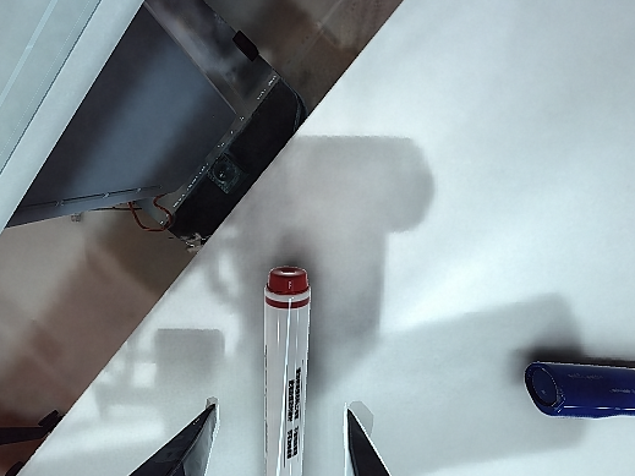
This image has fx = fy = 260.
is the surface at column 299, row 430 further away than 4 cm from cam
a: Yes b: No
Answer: a
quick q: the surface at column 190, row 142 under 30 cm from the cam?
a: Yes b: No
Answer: b
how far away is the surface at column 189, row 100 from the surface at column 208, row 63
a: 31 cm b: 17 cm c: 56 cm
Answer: a
